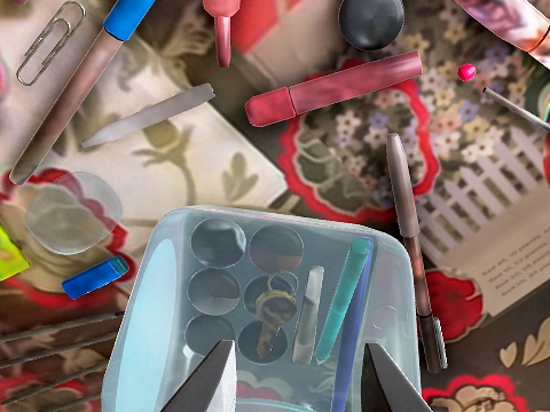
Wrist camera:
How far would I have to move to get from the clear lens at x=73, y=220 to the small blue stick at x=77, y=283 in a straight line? approximately 3 centimetres
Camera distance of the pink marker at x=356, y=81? approximately 22 centimetres
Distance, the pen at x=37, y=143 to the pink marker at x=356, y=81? approximately 14 centimetres
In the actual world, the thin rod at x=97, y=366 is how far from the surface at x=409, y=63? approximately 23 centimetres
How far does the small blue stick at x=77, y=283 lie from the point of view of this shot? approximately 27 centimetres
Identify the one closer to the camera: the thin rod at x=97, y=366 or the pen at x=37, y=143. the pen
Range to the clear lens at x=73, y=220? approximately 26 centimetres
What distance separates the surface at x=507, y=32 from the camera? approximately 21 centimetres
